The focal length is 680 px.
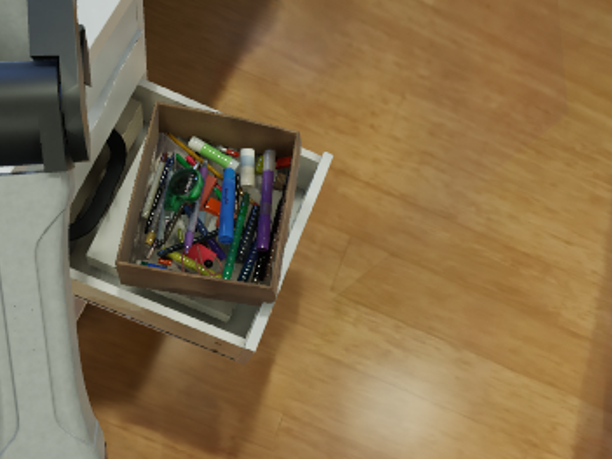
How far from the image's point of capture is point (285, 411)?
4.516 ft

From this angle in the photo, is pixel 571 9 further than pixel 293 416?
Yes

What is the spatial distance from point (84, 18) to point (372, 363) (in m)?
0.942

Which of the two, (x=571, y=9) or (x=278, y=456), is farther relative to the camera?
(x=571, y=9)

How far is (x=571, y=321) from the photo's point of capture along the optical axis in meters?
1.563

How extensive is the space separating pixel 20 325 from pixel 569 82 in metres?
1.690

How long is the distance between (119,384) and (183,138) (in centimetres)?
56.7

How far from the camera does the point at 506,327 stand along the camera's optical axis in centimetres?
152.8

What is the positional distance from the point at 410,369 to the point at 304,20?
878 mm

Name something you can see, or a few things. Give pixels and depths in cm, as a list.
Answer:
- headphones (102, 198): 100.8 cm
- purple marker (264, 245): 95.1 cm

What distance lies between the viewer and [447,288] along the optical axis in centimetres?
153.0

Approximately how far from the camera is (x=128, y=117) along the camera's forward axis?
3.482 feet

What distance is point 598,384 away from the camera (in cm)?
152.6

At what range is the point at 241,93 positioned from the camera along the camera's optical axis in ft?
5.207

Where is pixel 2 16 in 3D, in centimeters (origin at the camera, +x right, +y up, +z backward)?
(-19.3, 13.6, -44.2)

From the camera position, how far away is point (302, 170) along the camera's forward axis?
1.098 metres

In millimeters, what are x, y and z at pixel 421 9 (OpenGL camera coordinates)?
(301, 573, -1769)
